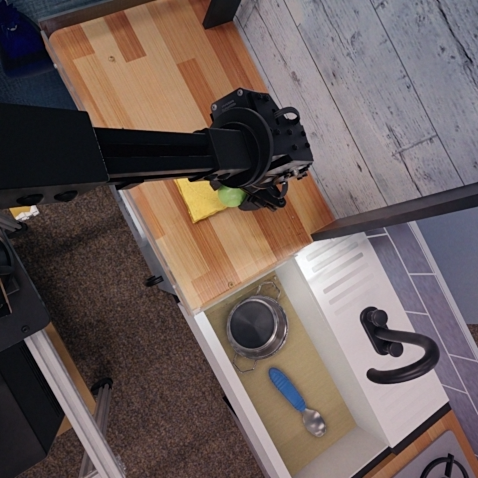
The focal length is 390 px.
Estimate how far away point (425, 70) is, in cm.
33.0
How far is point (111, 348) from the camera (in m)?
0.961
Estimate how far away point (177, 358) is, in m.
1.003
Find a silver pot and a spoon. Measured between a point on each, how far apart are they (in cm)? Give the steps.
Silver pot: pixel (265, 327), depth ≈ 62.9 cm
Spoon: pixel (318, 424), depth ≈ 62.8 cm
Offset across the image ≈ 17.9 cm
Depth offset = 62.9 − 62.8 = 0.1 cm
Total distance = √(offset across the image² + depth offset²) = √(17.9² + 0.1²) = 17.9 cm
